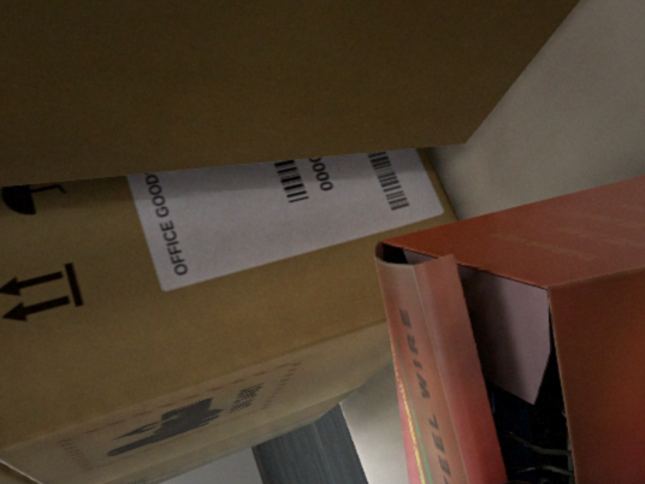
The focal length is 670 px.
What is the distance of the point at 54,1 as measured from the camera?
13.3 cm

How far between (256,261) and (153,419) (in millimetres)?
67

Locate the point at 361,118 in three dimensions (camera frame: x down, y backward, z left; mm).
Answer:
(-37, -202, -12)

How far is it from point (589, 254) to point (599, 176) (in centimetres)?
8.3

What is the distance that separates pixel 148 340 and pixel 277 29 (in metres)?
0.103

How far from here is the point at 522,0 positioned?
0.548 ft

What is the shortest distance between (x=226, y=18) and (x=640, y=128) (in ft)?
0.340

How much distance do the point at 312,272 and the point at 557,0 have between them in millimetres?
111

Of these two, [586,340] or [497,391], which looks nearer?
[586,340]

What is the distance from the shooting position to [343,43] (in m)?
0.167

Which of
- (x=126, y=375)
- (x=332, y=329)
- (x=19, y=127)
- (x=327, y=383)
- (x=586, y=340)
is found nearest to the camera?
(x=586, y=340)

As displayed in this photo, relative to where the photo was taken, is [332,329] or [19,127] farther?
[332,329]

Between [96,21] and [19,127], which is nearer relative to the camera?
[96,21]

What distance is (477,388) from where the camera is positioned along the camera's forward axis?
0.103 m

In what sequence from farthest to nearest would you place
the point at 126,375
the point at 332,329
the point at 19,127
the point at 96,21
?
the point at 332,329 > the point at 126,375 > the point at 19,127 > the point at 96,21

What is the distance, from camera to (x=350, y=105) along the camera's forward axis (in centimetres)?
19.4

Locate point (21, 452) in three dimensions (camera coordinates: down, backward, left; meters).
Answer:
(0.063, -0.201, 0.091)

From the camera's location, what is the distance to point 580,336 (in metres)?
0.096

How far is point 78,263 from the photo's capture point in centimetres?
21.0

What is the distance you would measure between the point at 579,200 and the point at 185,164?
0.114 meters

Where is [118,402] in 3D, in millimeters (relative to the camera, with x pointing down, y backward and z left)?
(47, -197, 60)

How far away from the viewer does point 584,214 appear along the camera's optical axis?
0.134 metres

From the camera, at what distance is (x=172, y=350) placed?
20.6 centimetres
